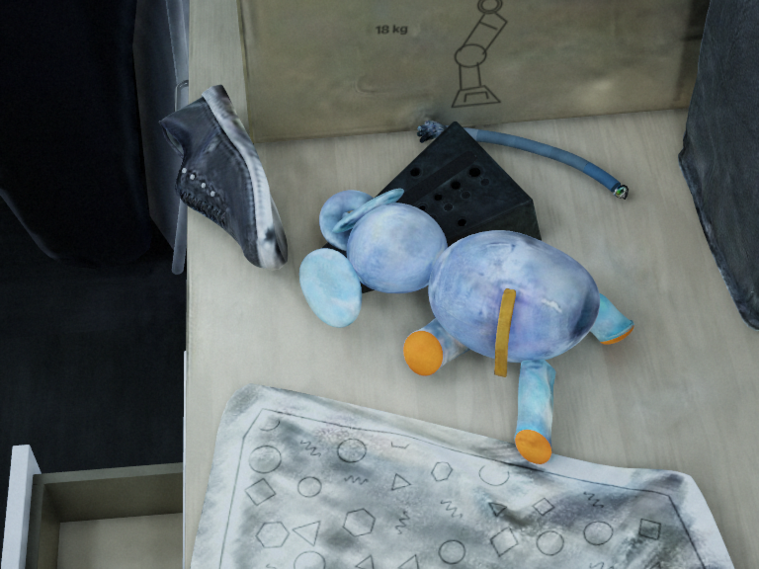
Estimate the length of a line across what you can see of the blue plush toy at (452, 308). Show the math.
Physical span ≈ 15.2 cm
Opposite edges: (411, 369), (505, 231)
Span in pixels = √((505 − 411)² + (369 − 231)²) = 167 px
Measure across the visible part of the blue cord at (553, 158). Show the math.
Physical span ≈ 16.6 cm
Opposite edges: (479, 129), (628, 188)
Span in pixels = √((628 − 479)² + (188 − 129)²) = 160 px
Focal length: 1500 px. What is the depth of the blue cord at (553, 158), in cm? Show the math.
Distance from the camera = focal length × physical span / span in pixels = 1500 × 16.6 / 160 = 155.6 cm
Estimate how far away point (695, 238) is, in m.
1.442
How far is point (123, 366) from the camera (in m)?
2.452
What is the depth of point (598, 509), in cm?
123.8
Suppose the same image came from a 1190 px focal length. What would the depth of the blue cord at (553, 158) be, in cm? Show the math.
Distance from the camera = focal length × physical span / span in pixels = 1190 × 16.6 / 160 = 123.5 cm
